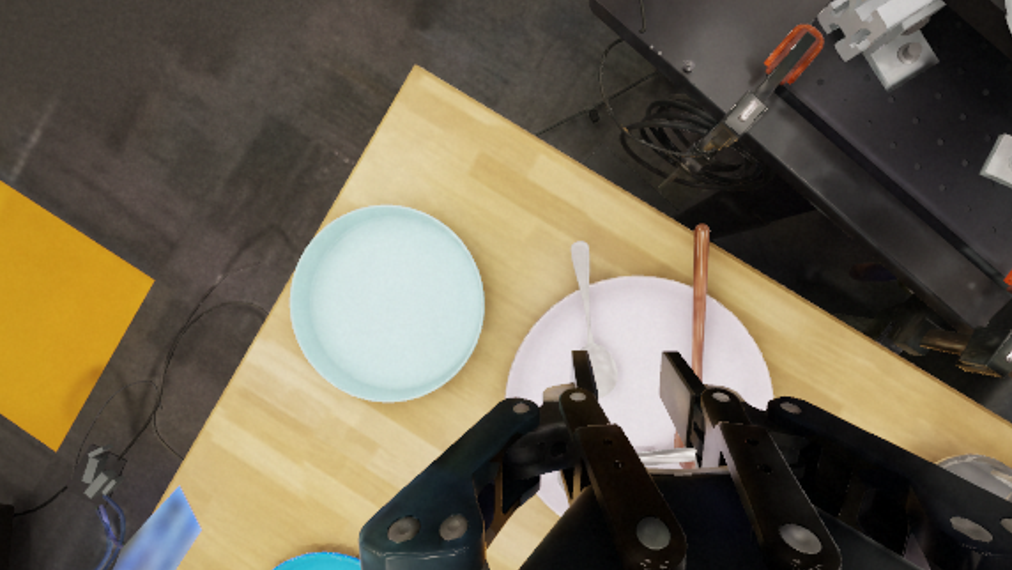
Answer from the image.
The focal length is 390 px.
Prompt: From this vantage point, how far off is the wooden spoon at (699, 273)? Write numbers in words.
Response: Three hundred forty-one millimetres.

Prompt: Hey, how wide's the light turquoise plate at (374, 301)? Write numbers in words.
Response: One hundred eighty-four millimetres.

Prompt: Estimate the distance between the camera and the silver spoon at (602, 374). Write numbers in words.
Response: Three hundred seventy-four millimetres.

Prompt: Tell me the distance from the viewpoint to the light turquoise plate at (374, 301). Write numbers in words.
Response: Three hundred eighty-four millimetres.

